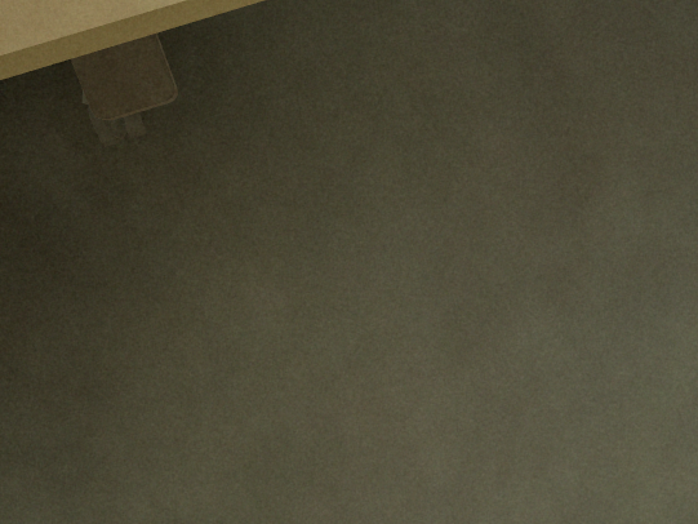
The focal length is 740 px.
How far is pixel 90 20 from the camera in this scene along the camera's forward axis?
141 mm

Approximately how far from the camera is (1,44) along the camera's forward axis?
140 millimetres

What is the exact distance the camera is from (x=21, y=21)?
0.14 m

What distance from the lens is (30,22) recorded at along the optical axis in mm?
140

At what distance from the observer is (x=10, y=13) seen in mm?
139
